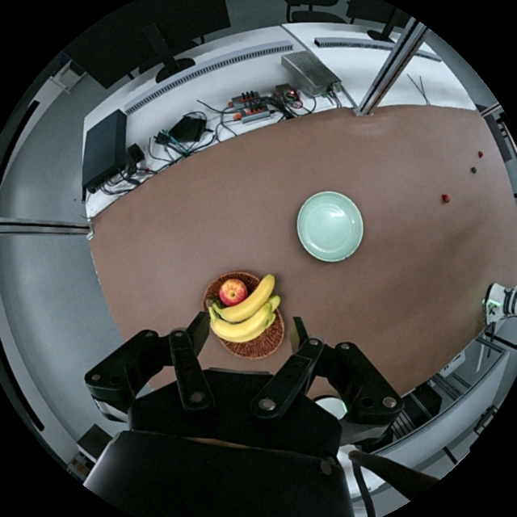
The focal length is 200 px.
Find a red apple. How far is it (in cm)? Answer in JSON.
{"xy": [233, 292], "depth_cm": 50.5}
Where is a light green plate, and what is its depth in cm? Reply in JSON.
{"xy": [338, 216], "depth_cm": 54.1}
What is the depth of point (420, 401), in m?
0.92
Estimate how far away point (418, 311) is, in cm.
54.5
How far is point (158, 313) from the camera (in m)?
0.60
